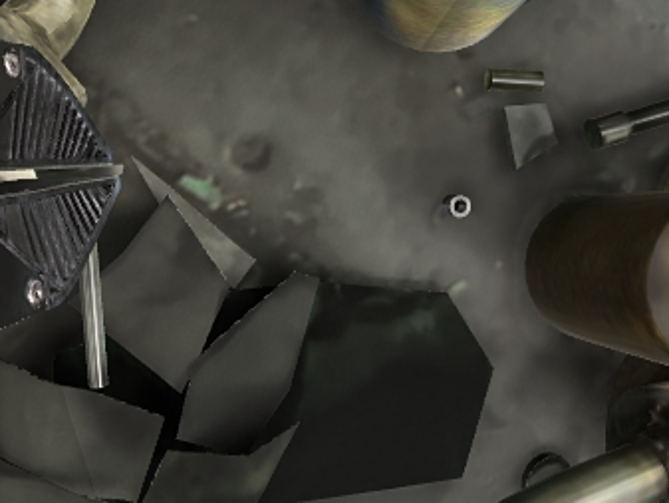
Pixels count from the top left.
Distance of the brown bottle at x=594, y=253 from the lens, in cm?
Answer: 24.4 centimetres
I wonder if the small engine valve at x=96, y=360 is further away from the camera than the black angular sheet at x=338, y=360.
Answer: No
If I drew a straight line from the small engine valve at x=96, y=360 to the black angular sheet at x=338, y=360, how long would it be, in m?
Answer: 0.100 metres
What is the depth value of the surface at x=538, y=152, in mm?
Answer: 292 millimetres
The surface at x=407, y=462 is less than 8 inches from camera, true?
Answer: No
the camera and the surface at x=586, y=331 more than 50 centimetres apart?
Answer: No
